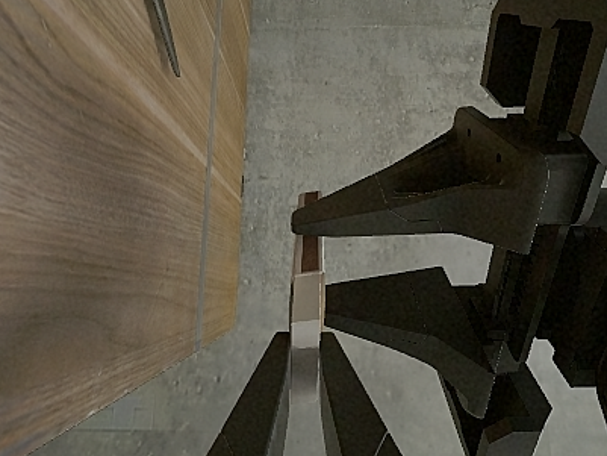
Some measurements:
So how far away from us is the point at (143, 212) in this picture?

30.3 cm

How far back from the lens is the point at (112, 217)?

25.8 cm

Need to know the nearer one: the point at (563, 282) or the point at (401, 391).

the point at (563, 282)

